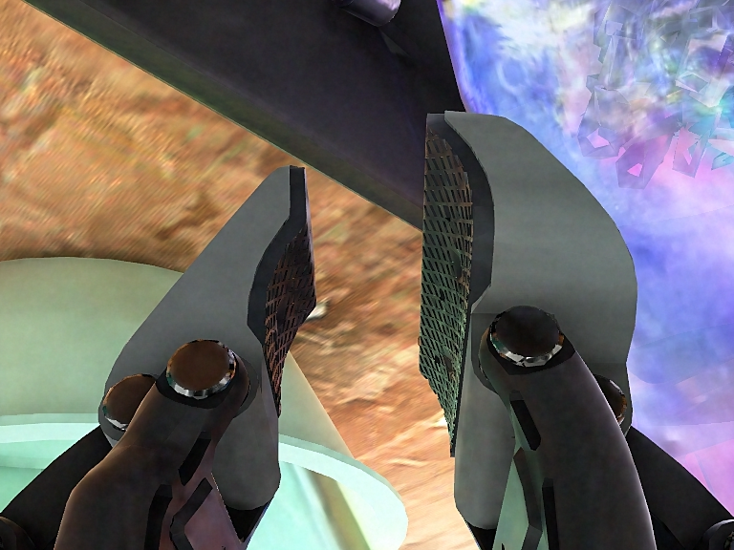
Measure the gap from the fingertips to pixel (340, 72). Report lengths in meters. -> Pixel (340, 72) is 0.075 meters away.
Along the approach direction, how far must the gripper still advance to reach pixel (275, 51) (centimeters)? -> Looks like 5.6 centimeters.
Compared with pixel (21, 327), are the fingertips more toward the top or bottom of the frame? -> The fingertips are nearer the top of the frame than pixel (21, 327).
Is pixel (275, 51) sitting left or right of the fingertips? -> Left, as far as I can tell.
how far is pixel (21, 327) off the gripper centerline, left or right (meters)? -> Something like 0.113 meters to the left.
